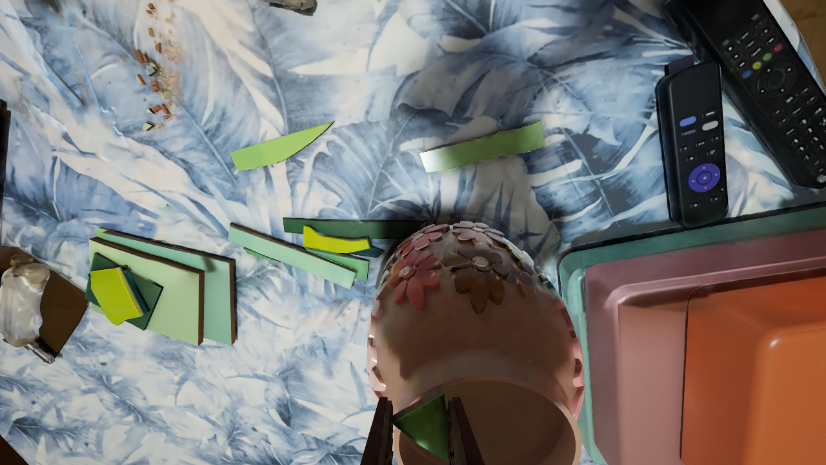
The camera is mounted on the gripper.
The small black remote control at (x=699, y=168): still ahead of the fingertips after they advance 2.4in in the direction they face? Answer yes or no.

yes

From the wrist cam's point of view, where is the light green tile strip at (x=517, y=136) relative to the gripper's aim, horizontally and vertically?

right by 4in; up by 7in

Is the large mint tile at (x=221, y=282) rightward of where the gripper currently is? Answer yes or no.

no

How far ahead along the tool axis is the large mint tile at (x=221, y=282) from the TCP?

8in

